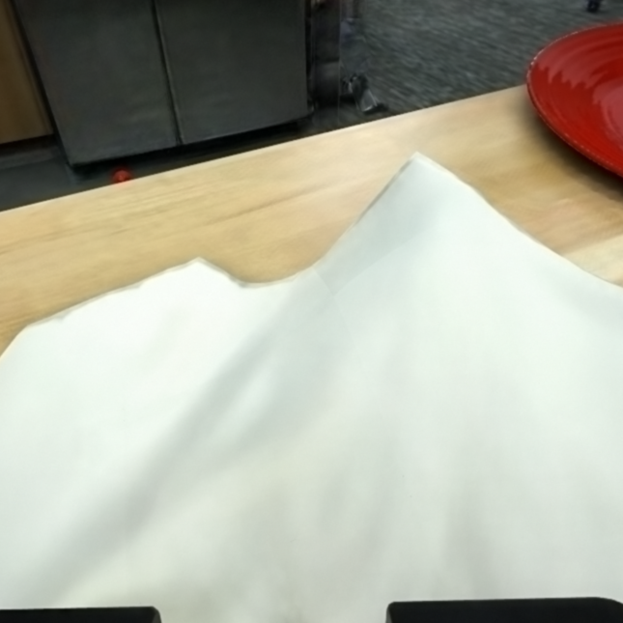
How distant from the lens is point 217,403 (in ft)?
0.712

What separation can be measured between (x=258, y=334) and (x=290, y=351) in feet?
0.091

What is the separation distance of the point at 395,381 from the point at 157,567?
87 millimetres

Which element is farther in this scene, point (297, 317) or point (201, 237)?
point (201, 237)

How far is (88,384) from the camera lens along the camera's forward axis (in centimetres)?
24.3

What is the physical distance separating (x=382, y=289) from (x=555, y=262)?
5.9 centimetres

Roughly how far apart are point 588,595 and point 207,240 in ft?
0.779

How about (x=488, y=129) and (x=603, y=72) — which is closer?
(x=488, y=129)

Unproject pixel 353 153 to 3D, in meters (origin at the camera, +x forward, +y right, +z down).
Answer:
(0.382, 0.026, -0.099)

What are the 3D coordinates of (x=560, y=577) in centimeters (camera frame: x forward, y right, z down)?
(14.8, 6.0, 6.4)

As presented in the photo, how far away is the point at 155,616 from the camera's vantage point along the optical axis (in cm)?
4.7

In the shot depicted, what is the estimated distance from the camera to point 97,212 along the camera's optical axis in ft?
1.123

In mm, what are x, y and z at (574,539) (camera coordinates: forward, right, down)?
(151, 65, 56)

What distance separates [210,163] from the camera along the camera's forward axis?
37.7 cm

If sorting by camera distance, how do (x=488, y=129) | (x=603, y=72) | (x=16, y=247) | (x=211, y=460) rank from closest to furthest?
(x=211, y=460), (x=16, y=247), (x=488, y=129), (x=603, y=72)

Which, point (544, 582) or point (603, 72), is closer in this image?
point (544, 582)

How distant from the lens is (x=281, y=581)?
170mm

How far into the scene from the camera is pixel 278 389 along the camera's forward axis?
203 mm

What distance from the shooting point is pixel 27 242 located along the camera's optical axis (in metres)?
0.324

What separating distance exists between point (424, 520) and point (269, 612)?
4.9cm

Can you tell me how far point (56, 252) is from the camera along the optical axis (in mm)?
317

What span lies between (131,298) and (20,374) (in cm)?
5.4

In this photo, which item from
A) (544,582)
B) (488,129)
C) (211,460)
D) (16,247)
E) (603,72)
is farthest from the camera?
(603,72)
